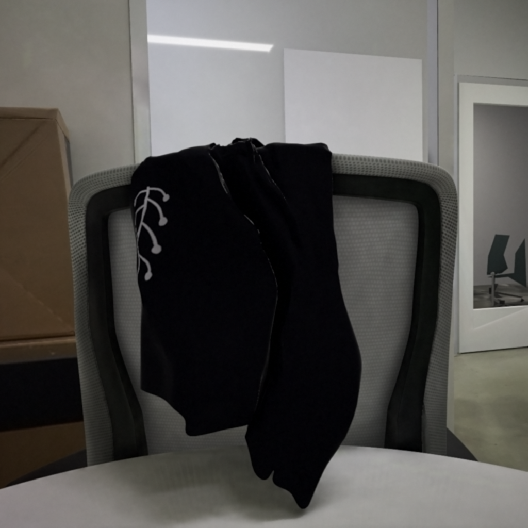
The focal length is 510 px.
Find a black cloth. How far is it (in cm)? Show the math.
Pixel: (266, 342)
Endpoints: (237, 137), (256, 475)
Size in the image = sqrt((256 - 237)^2 + (475 - 137)^2) = 339 px
Actual size: about 30.6 cm
Depth = focal length * actual size / size in the image = 510 * 30.6 / 339 = 46.0 cm
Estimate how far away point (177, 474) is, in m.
0.54
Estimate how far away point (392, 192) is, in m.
0.52
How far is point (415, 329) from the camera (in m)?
0.58
